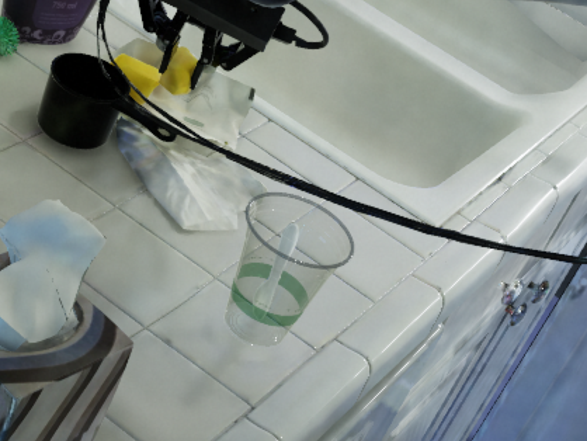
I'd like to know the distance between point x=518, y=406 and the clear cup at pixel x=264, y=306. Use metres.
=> 1.36 m
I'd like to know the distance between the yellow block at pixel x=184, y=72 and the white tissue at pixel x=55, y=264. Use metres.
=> 0.49 m
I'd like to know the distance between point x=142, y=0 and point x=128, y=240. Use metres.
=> 0.23 m
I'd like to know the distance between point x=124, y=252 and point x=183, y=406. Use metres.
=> 0.18 m
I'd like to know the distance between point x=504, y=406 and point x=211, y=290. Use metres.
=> 1.31 m
